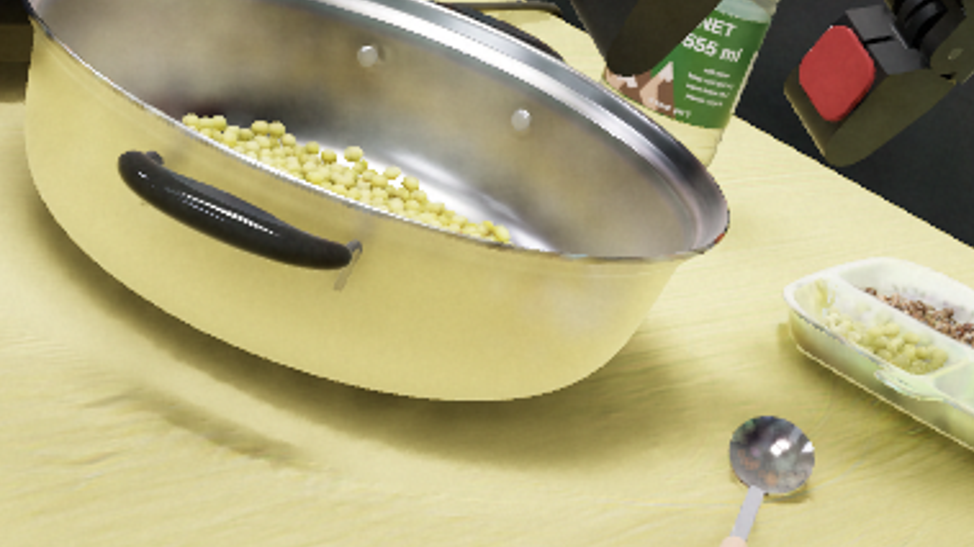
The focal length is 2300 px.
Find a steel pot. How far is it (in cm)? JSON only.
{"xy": [194, 217], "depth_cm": 69.7}
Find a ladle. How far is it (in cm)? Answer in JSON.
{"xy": [790, 455], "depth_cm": 86.6}
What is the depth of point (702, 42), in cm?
102.1
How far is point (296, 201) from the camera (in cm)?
73.6
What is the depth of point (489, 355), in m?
0.781
